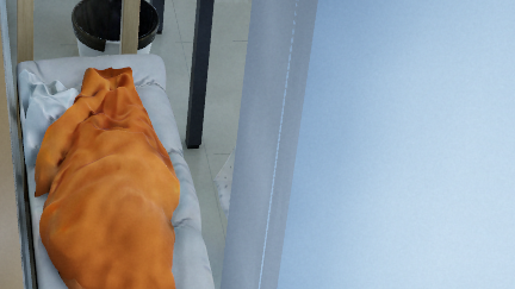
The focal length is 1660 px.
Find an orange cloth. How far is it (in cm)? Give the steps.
Location: (132, 189)
Opposite edges: (46, 200), (178, 200)
Size in pixels = 178 - 46 = 132 px
Real size ≈ 33.5 cm
Depth = focal length * real size / size in pixels = 1660 * 33.5 / 132 = 421.3 cm
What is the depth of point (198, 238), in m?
4.180
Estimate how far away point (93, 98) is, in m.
4.456
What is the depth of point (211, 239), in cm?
493.1
